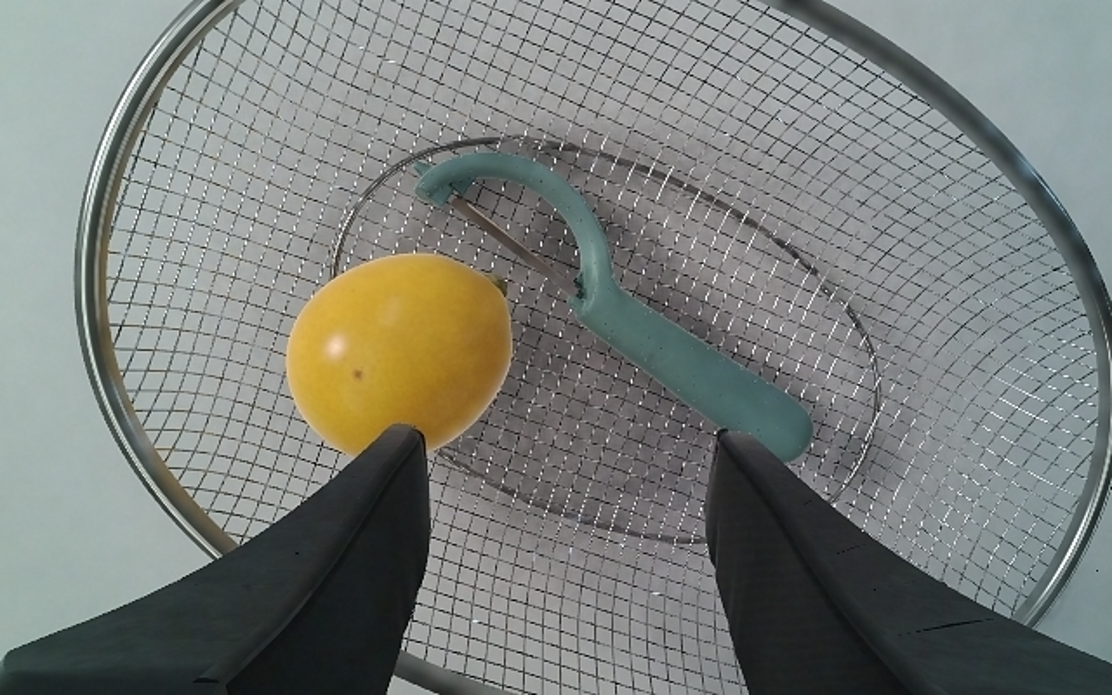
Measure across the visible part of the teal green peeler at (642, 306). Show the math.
True size ≈ 15.3 cm
Opposite edges: (453, 158), (811, 438)
Size in the image = √((811 − 453)² + (438 − 158)²) = 454 px
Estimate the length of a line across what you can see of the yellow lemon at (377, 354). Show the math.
True size ≈ 6.1 cm
Opposite edges: (287, 359), (512, 348)
Size in the image = √((512 − 287)² + (359 − 348)²) = 225 px
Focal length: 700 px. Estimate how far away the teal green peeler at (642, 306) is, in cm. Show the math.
Depth = focal length × true size ÷ size in the image = 700 × 15.3 ÷ 454 = 23.6 cm
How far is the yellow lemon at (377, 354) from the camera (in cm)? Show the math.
Depth = focal length × true size ÷ size in the image = 700 × 6.1 ÷ 225 = 19.0 cm
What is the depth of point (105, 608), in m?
0.247
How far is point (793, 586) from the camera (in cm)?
8.4
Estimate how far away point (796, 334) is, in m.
0.263
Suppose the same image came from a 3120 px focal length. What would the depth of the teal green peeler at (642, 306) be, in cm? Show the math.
Depth = focal length × true size ÷ size in the image = 3120 × 15.3 ÷ 454 = 105.1 cm
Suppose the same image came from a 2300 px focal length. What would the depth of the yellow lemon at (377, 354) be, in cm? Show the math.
Depth = focal length × true size ÷ size in the image = 2300 × 6.1 ÷ 225 = 62.4 cm
